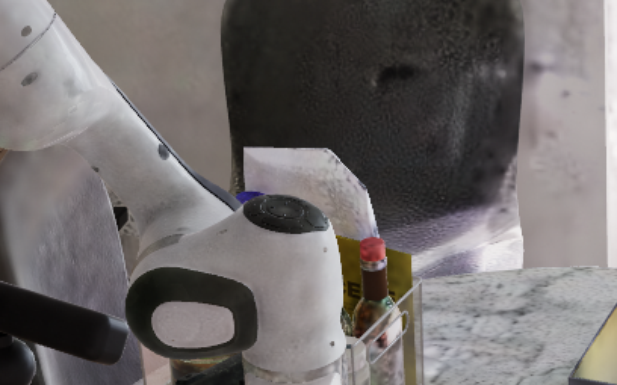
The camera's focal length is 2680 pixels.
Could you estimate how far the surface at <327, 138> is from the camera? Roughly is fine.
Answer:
375 centimetres
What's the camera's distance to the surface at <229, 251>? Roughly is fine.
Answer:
216 centimetres
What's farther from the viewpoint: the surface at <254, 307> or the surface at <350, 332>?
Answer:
the surface at <350, 332>
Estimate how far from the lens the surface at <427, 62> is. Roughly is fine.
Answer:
372 centimetres
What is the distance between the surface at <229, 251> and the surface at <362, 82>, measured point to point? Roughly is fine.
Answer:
159 centimetres
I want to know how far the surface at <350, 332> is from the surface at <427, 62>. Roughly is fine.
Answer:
118 centimetres
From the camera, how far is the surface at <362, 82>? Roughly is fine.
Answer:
374 centimetres
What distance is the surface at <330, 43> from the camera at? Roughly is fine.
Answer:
373 centimetres
